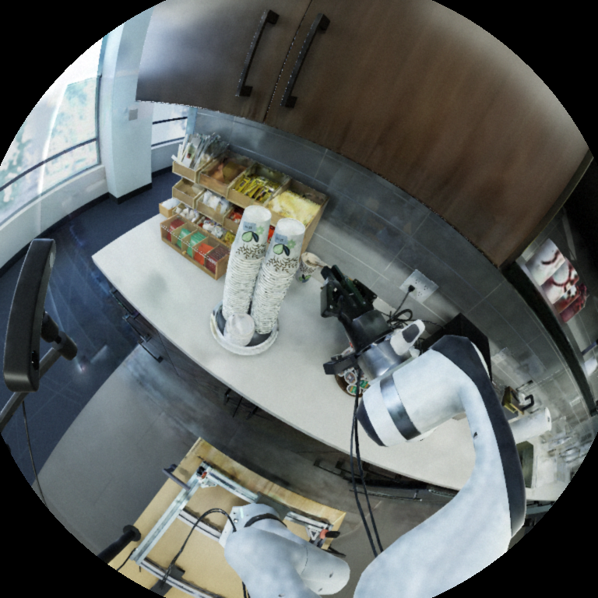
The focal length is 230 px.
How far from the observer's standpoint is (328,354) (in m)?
0.81

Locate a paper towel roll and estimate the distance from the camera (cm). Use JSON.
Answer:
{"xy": [516, 426], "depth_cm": 71.6}

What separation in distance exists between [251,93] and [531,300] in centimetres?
75.2

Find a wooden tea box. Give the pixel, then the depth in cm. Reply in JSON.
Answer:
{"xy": [198, 243], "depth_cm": 79.8}

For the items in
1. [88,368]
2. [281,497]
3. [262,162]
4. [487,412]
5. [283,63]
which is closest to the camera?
[487,412]

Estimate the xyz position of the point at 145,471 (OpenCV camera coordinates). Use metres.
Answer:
(-0.939, 1.054, 0.859)

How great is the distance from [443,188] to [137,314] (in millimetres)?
1045

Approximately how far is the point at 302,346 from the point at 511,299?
0.87 meters

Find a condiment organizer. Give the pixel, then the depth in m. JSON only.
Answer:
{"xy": [196, 188], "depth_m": 0.847}

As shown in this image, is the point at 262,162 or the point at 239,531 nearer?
the point at 239,531

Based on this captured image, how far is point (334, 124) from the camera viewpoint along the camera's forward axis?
0.33 metres

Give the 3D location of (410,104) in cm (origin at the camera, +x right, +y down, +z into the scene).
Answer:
(18.8, -32.7, 24.6)

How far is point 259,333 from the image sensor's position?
0.76 m

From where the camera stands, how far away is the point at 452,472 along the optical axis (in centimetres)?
61.3

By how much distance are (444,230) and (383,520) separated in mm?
1966

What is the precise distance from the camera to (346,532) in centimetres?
94.4

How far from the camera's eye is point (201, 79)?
0.33 meters

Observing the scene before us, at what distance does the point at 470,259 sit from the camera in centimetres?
63.1

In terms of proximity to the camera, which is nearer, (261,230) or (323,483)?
(261,230)

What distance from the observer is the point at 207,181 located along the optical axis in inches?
28.99
